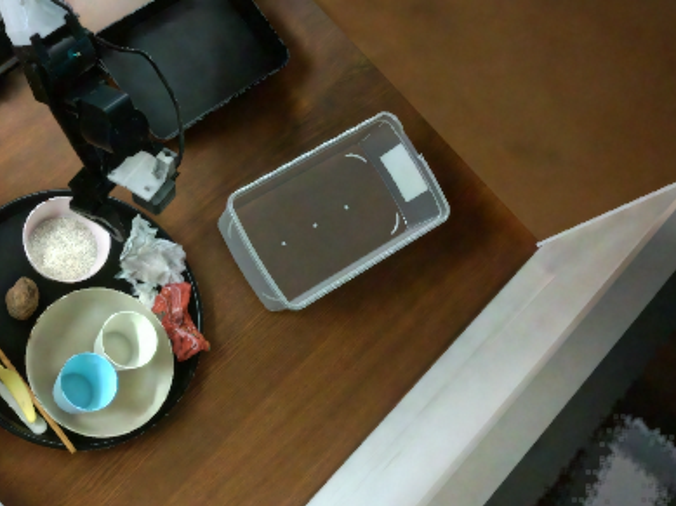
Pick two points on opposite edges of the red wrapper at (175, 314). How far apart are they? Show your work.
True size ~ 11.1 cm
Opposite edges: (166, 283), (189, 356)
Size in the image = sqrt((189 - 166)**2 + (356 - 283)**2) = 77 px
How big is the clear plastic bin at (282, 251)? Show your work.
True size ~ 33.2 cm
Opposite edges: (239, 267), (423, 157)
Size in the image = sqrt((423 - 239)**2 + (267 - 157)**2) = 214 px
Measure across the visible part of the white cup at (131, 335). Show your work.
True size ~ 8.0 cm
Opposite edges: (109, 363), (146, 318)
Size in the image = sqrt((146 - 109)**2 + (363 - 318)**2) = 58 px
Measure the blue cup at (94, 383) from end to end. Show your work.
True size ~ 8.3 cm
Opposite edges: (56, 383), (118, 383)
Size in the image = 118 - 56 = 62 px
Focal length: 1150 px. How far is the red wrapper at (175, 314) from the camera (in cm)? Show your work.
Distance from the camera = focal length * true size / size in the image = 1150 * 11.1 / 77 = 165.8 cm
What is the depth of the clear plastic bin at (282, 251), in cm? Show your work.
Distance from the camera = focal length * true size / size in the image = 1150 * 33.2 / 214 = 178.4 cm
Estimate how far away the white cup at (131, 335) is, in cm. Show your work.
Distance from the camera = focal length * true size / size in the image = 1150 * 8.0 / 58 = 158.6 cm
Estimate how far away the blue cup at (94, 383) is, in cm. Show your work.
Distance from the camera = focal length * true size / size in the image = 1150 * 8.3 / 62 = 154.0 cm
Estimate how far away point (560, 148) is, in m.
1.695
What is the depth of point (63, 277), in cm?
157.0
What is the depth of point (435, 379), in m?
1.688
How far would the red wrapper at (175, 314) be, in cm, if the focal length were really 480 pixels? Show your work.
Distance from the camera = focal length * true size / size in the image = 480 * 11.1 / 77 = 69.2 cm
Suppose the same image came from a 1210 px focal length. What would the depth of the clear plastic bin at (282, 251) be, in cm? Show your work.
Distance from the camera = focal length * true size / size in the image = 1210 * 33.2 / 214 = 187.7 cm
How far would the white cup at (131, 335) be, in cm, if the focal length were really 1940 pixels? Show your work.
Distance from the camera = focal length * true size / size in the image = 1940 * 8.0 / 58 = 267.6 cm
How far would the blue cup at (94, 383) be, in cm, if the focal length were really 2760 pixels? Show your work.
Distance from the camera = focal length * true size / size in the image = 2760 * 8.3 / 62 = 369.5 cm
